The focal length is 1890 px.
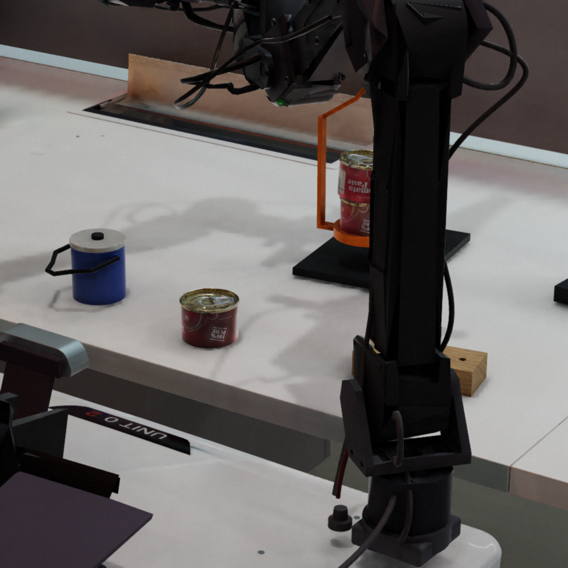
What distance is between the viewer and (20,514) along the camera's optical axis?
1346mm

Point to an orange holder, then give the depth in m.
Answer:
(351, 241), 1.851 m

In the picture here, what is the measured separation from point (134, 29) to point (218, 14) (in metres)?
0.140

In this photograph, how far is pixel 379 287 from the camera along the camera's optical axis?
1.318 metres

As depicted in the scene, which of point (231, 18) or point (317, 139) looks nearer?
point (231, 18)

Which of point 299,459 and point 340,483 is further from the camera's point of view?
point 299,459

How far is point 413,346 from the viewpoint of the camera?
1317 mm

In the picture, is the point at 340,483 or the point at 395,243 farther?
the point at 340,483

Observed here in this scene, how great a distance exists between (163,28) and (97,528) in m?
1.228

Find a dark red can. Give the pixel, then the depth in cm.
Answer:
[216,323], 170.8 cm

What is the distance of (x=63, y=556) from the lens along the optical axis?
1.300 meters

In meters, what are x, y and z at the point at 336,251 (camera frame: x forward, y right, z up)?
(1.918, 0.053, 0.033)

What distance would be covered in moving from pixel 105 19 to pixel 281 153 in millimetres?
397

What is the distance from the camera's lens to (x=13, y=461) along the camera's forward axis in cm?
92.9

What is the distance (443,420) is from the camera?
1.341 m

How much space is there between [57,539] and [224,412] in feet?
4.652

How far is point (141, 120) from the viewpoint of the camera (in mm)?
2362

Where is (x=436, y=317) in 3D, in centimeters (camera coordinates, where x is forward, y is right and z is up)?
(132.6, 10.7, -2.4)

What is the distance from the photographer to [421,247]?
1.295 metres
